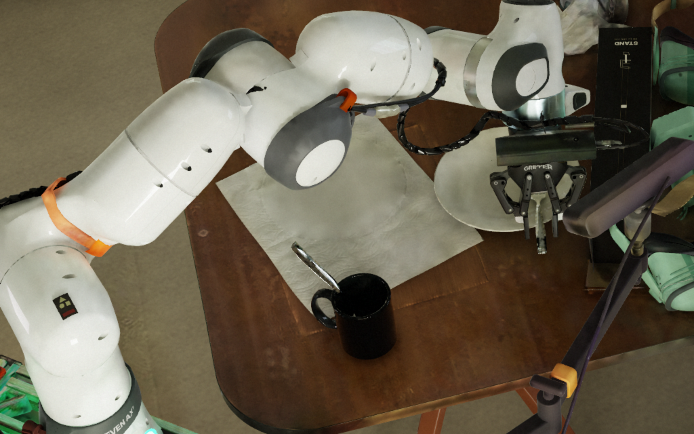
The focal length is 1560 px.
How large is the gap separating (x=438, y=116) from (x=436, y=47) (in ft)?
1.406

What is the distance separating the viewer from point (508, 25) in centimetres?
205.0

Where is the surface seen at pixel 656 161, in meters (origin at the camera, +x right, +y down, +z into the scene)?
(0.334, -0.060, 1.678)

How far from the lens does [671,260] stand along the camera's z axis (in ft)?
6.898

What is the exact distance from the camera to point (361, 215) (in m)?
2.363

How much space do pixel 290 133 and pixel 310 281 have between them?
59.6 centimetres

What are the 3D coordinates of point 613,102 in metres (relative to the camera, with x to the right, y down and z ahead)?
(0.404, -0.175, 2.365)

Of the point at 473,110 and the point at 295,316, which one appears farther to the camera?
the point at 473,110

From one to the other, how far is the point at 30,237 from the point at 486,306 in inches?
28.97

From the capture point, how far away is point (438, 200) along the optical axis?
7.619 feet

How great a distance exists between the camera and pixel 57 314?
1.662m

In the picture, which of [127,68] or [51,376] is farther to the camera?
[127,68]

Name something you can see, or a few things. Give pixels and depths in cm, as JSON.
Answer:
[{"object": "silver utensil", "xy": [320, 273], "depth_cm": 212.7}, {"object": "silver fork", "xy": [543, 237], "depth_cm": 224.2}, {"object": "black mug", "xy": [367, 287], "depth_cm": 217.1}]

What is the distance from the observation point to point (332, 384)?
2.151 m

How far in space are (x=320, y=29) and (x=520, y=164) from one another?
0.436m

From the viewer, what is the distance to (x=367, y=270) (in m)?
2.285

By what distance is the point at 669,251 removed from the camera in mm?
2109
